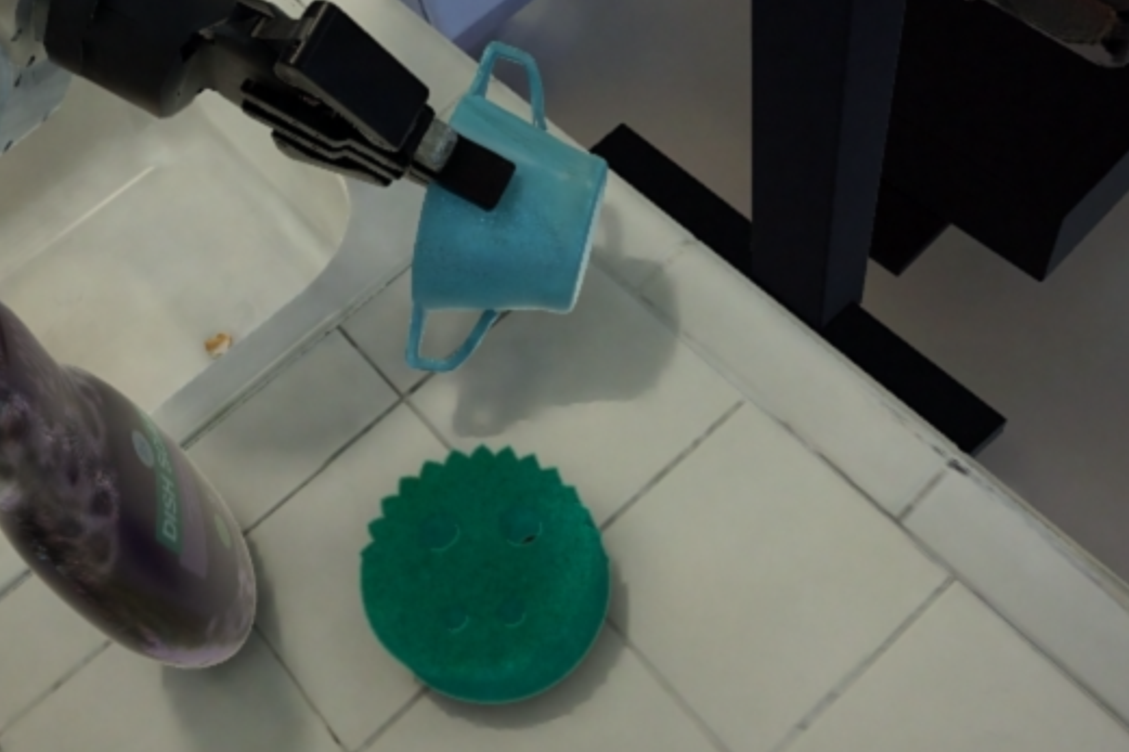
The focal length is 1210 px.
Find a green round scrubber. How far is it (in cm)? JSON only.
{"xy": [460, 512], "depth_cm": 48.7}
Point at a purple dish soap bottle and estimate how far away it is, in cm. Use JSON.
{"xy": [98, 471], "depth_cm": 40.7}
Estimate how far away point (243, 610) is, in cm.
49.5
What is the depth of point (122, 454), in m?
0.43
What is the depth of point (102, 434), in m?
0.42
